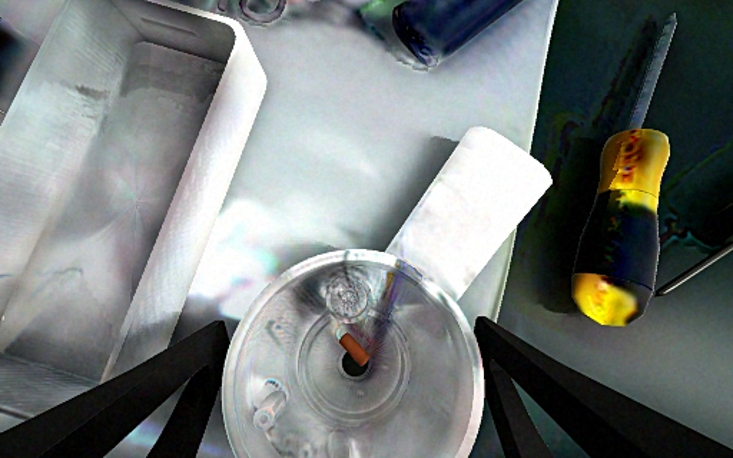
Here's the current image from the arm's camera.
- Which direction, left or right, aligns the end effector with the spot at (413, 140)?
- right
- What is the lateral distance, with direction, from the gripper tips to the spot at (579, 325)?
- right: 0.117 metres
- Determine the vertical component, in the gripper camera image, of the spot at (413, 140)'s offset from the gripper's pointing line.
- up: 0.061 metres
